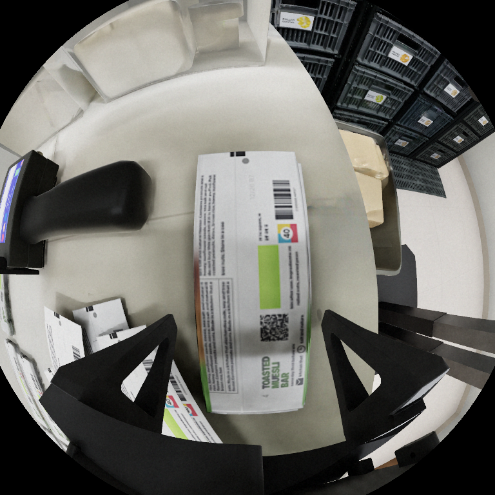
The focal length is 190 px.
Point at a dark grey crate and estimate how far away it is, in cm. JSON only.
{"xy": [323, 47], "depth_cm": 37.4}
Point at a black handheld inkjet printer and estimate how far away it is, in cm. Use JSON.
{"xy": [124, 209], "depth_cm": 10.9}
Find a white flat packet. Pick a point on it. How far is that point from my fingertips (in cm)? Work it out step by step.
Where the fingertips would meet: at (249, 323), depth ≈ 10.6 cm
White flat packet: at (240, 234), depth ≈ 12.8 cm
Forward = object depth − fingertip depth = 12.8 − 10.6 = 2.2 cm
Right of the fingertips ≈ -0.6 cm
Down from the fingertips ≈ -5.4 cm
Straight-line distance = √(forward² + right² + down²) = √(2.2² + (-0.6)² + (-5.4)²) = 5.9 cm
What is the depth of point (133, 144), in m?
0.16
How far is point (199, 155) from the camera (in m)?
0.14
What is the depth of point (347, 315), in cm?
13.8
